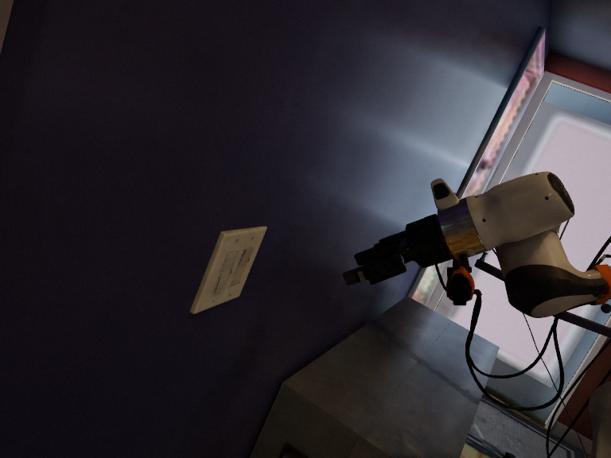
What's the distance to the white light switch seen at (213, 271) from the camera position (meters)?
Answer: 0.71 meters
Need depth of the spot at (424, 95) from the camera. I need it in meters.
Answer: 1.24 meters
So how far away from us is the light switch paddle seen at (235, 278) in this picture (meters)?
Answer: 0.78 meters
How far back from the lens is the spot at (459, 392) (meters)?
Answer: 1.65 meters
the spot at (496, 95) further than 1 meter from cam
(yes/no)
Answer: Yes
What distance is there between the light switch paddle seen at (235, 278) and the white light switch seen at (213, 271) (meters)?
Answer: 0.08 meters
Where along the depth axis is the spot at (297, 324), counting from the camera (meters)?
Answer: 1.21 meters
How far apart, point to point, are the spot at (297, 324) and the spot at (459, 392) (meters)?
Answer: 0.73 meters
